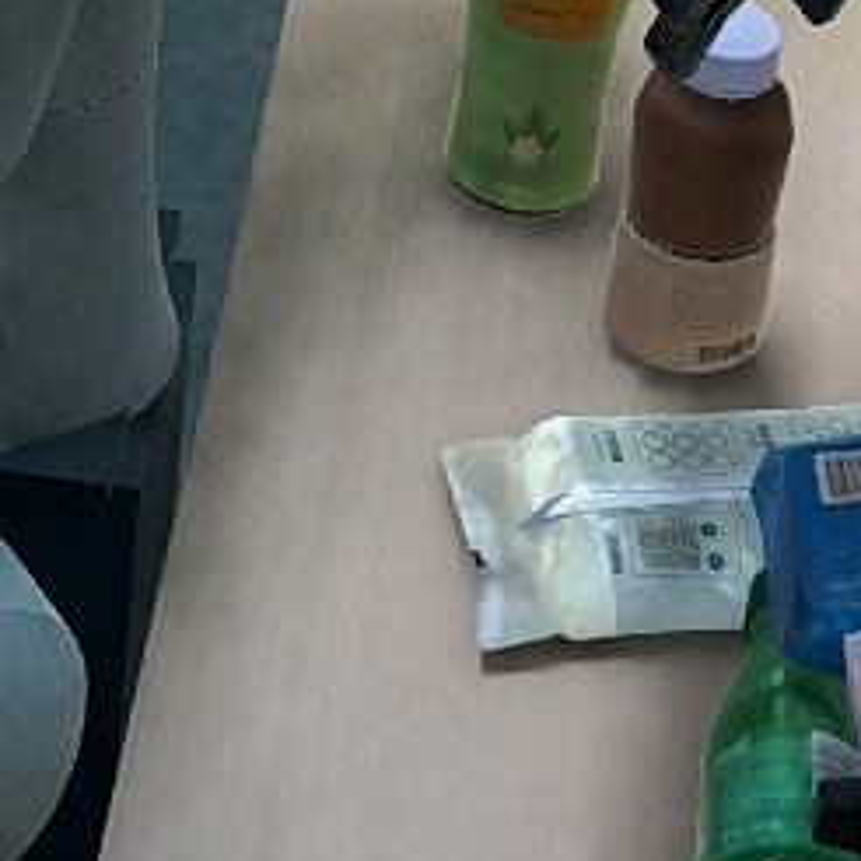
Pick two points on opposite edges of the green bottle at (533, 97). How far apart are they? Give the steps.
Actual size ≈ 5.9 cm
Opposite edges: (458, 87), (605, 107)
Size in pixels = √((605 - 458)² + (107 - 87)²) = 148 px
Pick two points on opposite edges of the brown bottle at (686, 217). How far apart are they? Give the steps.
Actual size ≈ 6.1 cm
Opposite edges: (620, 208), (776, 231)
Size in pixels = √((776 - 620)² + (231 - 208)²) = 158 px
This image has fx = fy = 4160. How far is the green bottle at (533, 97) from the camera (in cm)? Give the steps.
Depth = focal length · actual size / size in pixels = 4160 · 5.9 / 148 = 165.8 cm
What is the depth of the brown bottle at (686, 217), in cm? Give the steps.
Depth = focal length · actual size / size in pixels = 4160 · 6.1 / 158 = 160.6 cm
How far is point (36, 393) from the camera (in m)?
1.518
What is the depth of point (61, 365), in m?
1.520
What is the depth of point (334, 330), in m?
1.625
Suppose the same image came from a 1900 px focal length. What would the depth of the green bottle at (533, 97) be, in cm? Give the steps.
Depth = focal length · actual size / size in pixels = 1900 · 5.9 / 148 = 75.7 cm
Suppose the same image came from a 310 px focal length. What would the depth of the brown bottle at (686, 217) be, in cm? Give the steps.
Depth = focal length · actual size / size in pixels = 310 · 6.1 / 158 = 12.0 cm
